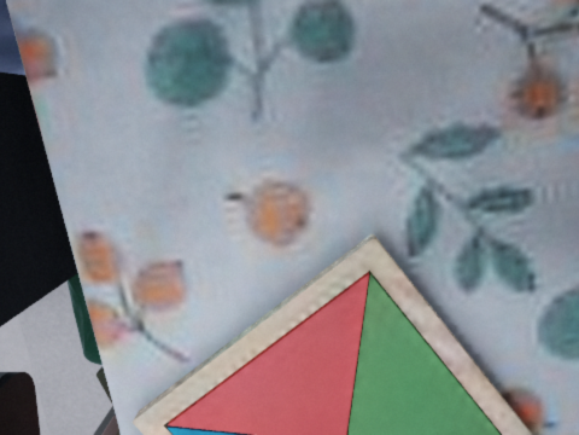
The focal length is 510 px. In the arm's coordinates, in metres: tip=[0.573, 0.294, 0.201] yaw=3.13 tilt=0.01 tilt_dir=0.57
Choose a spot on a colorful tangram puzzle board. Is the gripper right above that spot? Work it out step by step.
Colorful tangram puzzle board: pixel (175, 399)
Going straight down, the gripper lands at: (311, 241)
Error right in the image ≈ -0.052 m
Error up in the image ≈ -0.062 m
Image right, in the arm's axes = (cos(yaw), sin(yaw)) = (cos(3.13), sin(3.13)) = (-1.000, 0.012)
Image up, in the arm's axes = (-sin(yaw), cos(yaw)) = (-0.012, -1.000)
Move = error right · image right + error up · image up = -0.052 · (-1.000, 0.012) + (-0.062) · (-0.012, -1.000) = (0.053, 0.061) m
Target = tip + move = (0.573, 0.294) + (0.053, 0.061) = (0.626, 0.355) m
Distance to move = √(0.053² + 0.061²) = 0.081 m
Lined up (within 0.02 m)? 0.081 ≥ 0.02, so no
